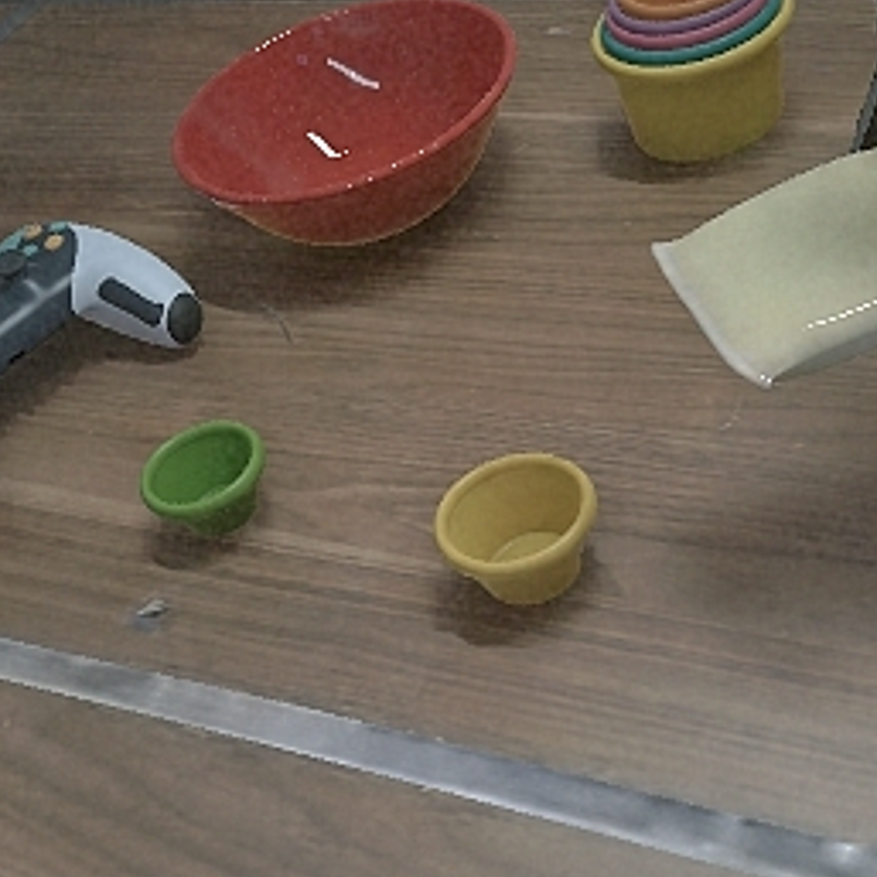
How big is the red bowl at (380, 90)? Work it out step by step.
Physical size ≈ 15.1 cm
Edges: (210, 197), (516, 44)
Size in the image = √((516 - 210)² + (197 - 44)²) = 342 px
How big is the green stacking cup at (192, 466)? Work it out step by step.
Physical size ≈ 4.6 cm
Edges: (156, 450), (259, 497)
Size in the image = √((259 - 156)² + (497 - 450)²) = 113 px
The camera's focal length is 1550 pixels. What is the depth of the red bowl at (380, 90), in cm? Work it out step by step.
Distance = focal length · physical size / size in the image = 1550 · 15.1 / 342 = 68.4 cm
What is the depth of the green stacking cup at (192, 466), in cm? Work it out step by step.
Distance = focal length · physical size / size in the image = 1550 · 4.6 / 113 = 63.1 cm
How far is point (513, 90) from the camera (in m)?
0.766
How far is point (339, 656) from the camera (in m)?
0.541
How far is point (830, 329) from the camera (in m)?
0.425
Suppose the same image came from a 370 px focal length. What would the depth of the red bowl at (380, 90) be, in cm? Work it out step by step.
Distance = focal length · physical size / size in the image = 370 · 15.1 / 342 = 16.3 cm
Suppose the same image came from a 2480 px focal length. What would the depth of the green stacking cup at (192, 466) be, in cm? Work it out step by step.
Distance = focal length · physical size / size in the image = 2480 · 4.6 / 113 = 101.0 cm
